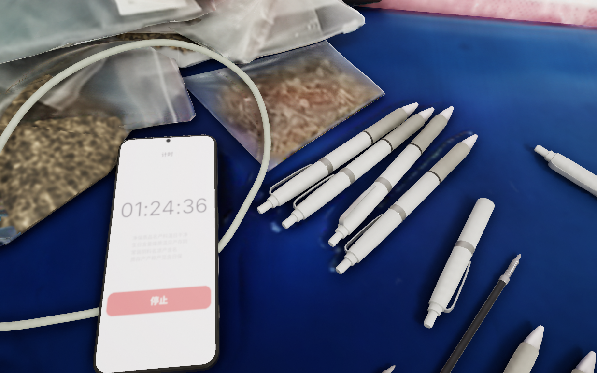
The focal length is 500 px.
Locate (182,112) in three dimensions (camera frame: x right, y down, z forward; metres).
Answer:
(-0.085, -0.054, 0.361)

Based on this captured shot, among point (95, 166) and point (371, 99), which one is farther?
point (371, 99)

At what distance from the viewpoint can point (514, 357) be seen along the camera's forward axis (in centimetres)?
27.4

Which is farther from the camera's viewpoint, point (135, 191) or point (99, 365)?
point (135, 191)

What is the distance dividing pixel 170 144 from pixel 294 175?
8.9cm

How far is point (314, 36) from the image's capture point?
0.378 m

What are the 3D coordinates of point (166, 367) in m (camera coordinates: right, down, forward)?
(-0.070, 0.096, 0.264)

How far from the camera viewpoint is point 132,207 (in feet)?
1.035

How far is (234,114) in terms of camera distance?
364mm

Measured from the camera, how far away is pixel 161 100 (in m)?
0.364

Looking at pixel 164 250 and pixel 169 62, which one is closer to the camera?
pixel 164 250

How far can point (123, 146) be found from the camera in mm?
341

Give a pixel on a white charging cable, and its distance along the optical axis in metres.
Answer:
(155, 43), 0.352 metres

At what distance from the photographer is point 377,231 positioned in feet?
1.015

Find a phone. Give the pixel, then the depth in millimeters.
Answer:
(178, 329), 275 millimeters

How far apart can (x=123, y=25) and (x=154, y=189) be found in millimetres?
117

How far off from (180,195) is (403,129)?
6.34 inches

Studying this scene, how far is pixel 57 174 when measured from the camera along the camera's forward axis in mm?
321

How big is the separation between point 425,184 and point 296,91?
0.121 m
